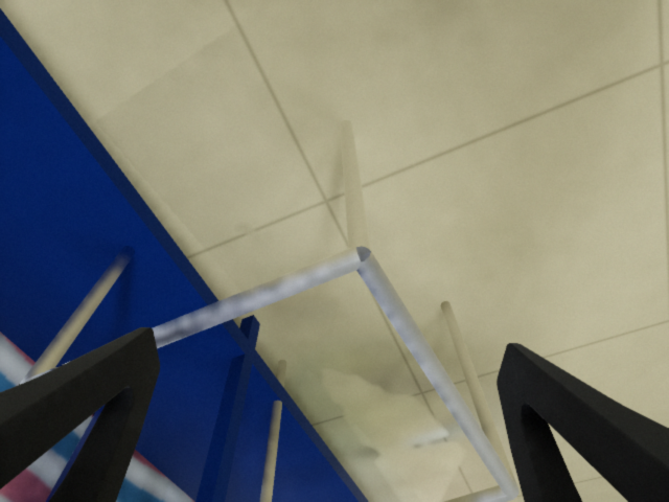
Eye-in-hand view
Under 60 centimetres from my fingertips to the point at (x=212, y=305)? Answer yes or no.
yes

